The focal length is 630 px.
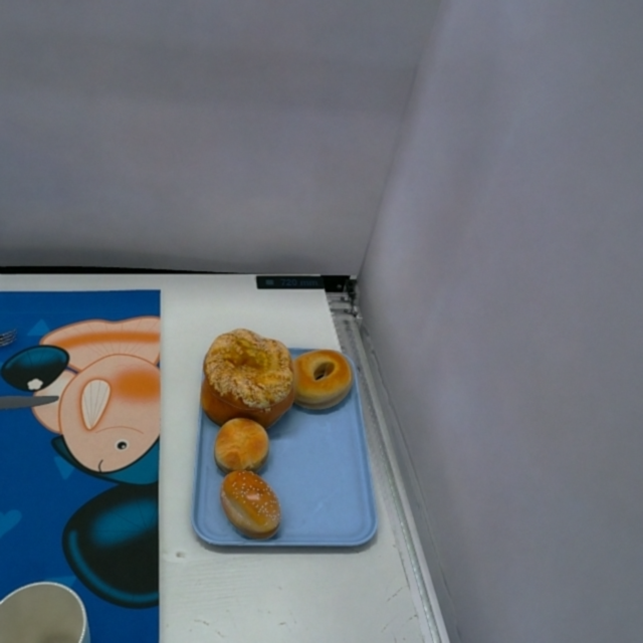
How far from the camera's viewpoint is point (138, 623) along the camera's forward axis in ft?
2.101

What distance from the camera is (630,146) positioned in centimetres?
48.3

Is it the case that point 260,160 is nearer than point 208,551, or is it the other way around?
point 208,551

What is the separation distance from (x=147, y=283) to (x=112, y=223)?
10.9 cm

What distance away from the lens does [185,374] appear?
88.6 cm

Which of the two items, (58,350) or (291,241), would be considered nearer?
(58,350)

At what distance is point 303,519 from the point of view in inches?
29.54

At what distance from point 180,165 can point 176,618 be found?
59.5 centimetres

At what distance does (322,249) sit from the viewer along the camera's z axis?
3.464 feet

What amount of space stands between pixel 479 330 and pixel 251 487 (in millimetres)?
316

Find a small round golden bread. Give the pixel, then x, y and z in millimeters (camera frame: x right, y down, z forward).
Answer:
[239, 449], at (-100, 156, 760)

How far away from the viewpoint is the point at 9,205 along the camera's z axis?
0.911m

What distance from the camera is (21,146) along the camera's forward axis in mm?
847

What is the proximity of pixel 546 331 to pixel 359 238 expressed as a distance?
0.512 m

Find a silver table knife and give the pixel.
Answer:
(17, 401)

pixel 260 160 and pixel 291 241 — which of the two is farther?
pixel 291 241

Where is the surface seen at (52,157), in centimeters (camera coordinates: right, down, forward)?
(-37.2, -22.8, 86.6)

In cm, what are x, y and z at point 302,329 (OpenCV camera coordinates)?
(-2.9, 1.2, 98.7)

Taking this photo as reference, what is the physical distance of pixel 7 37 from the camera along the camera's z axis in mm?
745

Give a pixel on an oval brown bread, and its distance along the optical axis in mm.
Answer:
(255,501), 709 mm
